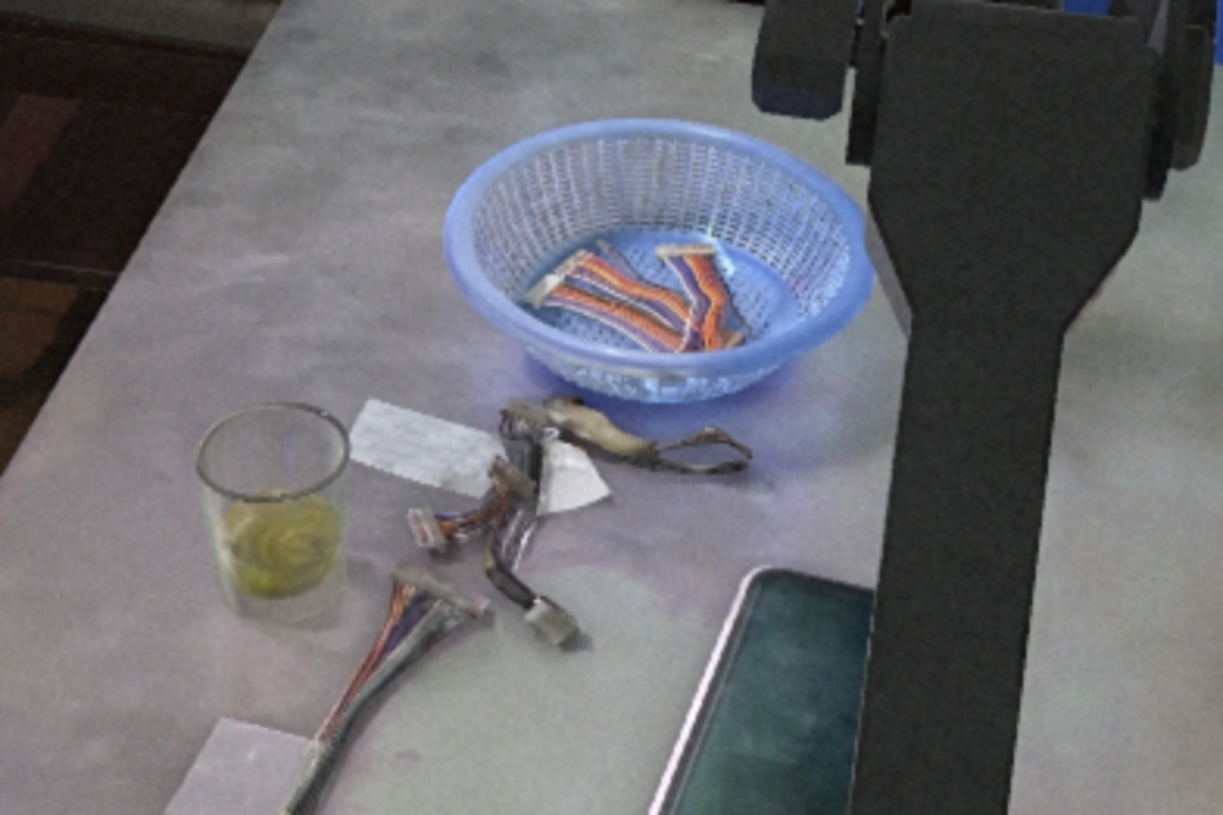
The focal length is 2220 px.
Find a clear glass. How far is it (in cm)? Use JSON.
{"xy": [251, 513], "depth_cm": 79.5}
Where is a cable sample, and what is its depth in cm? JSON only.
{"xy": [597, 423], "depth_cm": 92.1}
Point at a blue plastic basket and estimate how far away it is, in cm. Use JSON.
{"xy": [478, 282], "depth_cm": 93.4}
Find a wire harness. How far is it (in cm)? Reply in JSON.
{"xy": [638, 320], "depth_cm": 98.7}
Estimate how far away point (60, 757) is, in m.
0.782
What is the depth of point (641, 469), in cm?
92.2
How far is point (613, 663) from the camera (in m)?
0.837
